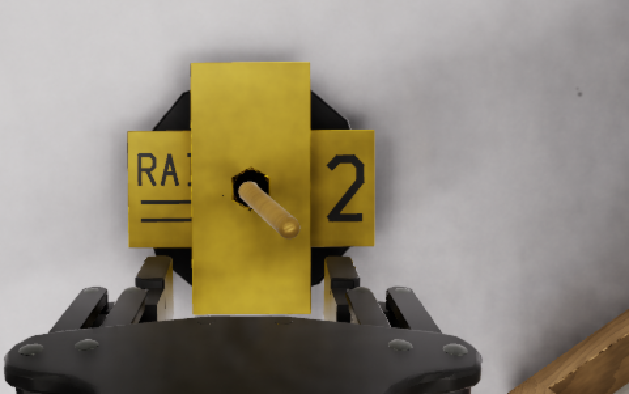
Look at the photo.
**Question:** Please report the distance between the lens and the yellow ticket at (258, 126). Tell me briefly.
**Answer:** The distance between the lens and the yellow ticket at (258, 126) is 21.2 cm.

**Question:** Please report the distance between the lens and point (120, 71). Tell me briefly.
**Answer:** The distance between the lens and point (120, 71) is 22.7 cm.

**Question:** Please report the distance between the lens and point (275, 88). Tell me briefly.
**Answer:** The distance between the lens and point (275, 88) is 21.2 cm.

